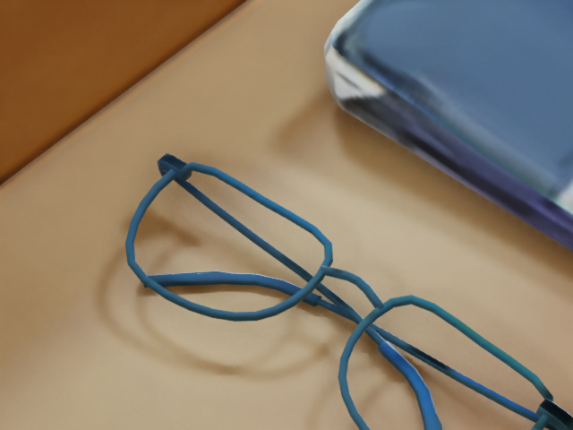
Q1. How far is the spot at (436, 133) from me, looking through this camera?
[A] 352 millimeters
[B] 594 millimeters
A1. B

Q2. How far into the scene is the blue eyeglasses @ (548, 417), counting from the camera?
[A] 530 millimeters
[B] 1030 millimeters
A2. A

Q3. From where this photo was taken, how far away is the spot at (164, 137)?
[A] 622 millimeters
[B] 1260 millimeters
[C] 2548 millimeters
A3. A

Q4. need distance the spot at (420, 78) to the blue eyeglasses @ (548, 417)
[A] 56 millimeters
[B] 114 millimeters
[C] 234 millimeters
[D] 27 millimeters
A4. B

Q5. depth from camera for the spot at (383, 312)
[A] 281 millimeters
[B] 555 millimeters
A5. B

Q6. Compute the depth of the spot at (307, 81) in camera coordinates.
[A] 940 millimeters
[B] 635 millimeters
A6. B

